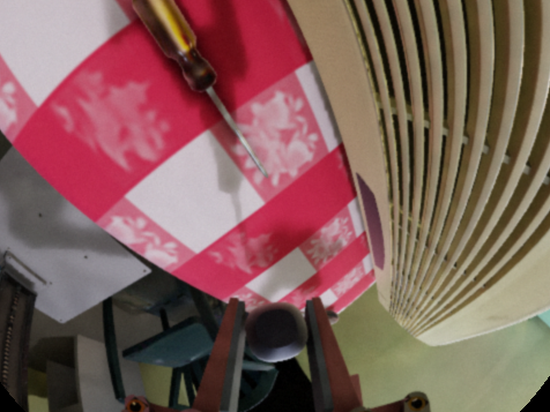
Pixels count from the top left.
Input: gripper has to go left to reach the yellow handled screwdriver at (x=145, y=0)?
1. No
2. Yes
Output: 2.
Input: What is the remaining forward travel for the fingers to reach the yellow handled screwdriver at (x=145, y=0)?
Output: 2.3 centimeters.
